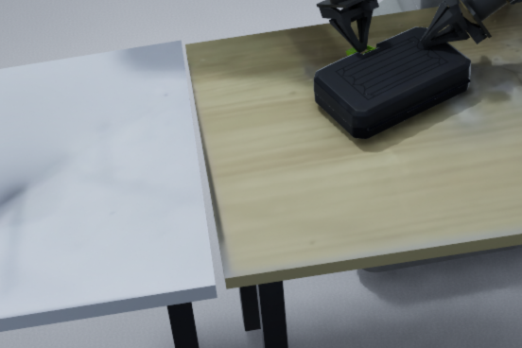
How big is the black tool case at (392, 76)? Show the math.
Actual span ≈ 25.4 cm
Edge pixels: (324, 110), (454, 47)
Span in pixels = √((454 - 324)² + (110 - 47)²) = 144 px
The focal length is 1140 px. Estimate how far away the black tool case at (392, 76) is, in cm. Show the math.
Depth = focal length × actual span / span in pixels = 1140 × 25.4 / 144 = 201.1 cm
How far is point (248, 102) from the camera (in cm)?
202.2
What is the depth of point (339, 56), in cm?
209.2
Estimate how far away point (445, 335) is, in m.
2.532
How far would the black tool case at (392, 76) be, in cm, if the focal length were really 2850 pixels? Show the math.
Depth = focal length × actual span / span in pixels = 2850 × 25.4 / 144 = 502.7 cm
